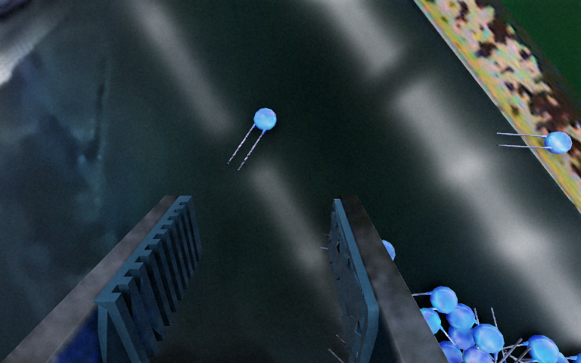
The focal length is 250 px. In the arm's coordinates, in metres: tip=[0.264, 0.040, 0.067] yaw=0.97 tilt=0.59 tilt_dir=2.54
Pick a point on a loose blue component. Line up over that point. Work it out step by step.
Loose blue component: pixel (262, 115)
Spot straight below the gripper: (273, 223)
Offset right in the image ≈ -0.006 m
Offset up in the image ≈ 0.060 m
Image right, in the arm's axes = (cos(yaw), sin(yaw)) = (cos(0.97), sin(0.97)) = (0.565, 0.825)
Image up, in the arm's axes = (-sin(yaw), cos(yaw)) = (-0.825, 0.565)
Move = offset right * image right + offset up * image up = -0.006 * (0.565, 0.825) + 0.060 * (-0.825, 0.565) = (-0.053, 0.029) m
New position = tip + move = (0.264, 0.040) + (-0.053, 0.029) = (0.211, 0.069) m
Distance to move = sqrt((-0.053)^2 + 0.029^2) = 0.060 m
Lined up already (within 0.02 m)? 0.060 >= 0.02, so no
